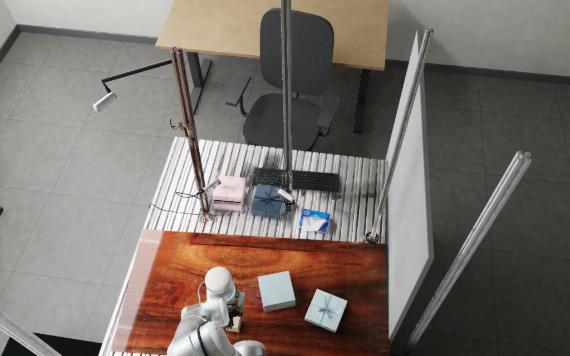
Less than 1 meter from the camera: is that where the light blue gift box at (271, 296) is?
1. No 2. Yes

1

does the camera sit more than 2 meters from the blue tissue pack at (320, 218)
1. Yes 2. No

1

Estimate depth: the point at (481, 266).
1. 1.81 meters 2. 3.29 meters 3. 0.99 meters

2

